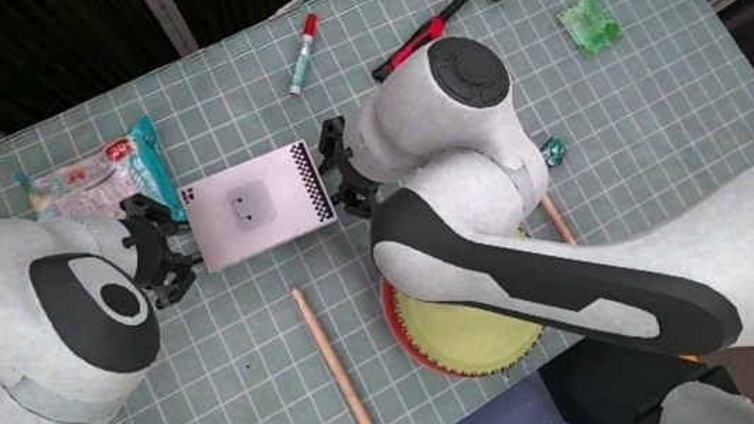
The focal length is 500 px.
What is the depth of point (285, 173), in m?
0.659
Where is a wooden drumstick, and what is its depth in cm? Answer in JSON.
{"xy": [316, 331], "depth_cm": 72.3}
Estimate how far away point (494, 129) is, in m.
0.395
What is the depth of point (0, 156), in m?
0.738
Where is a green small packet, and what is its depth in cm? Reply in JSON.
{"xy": [590, 28], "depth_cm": 87.9}
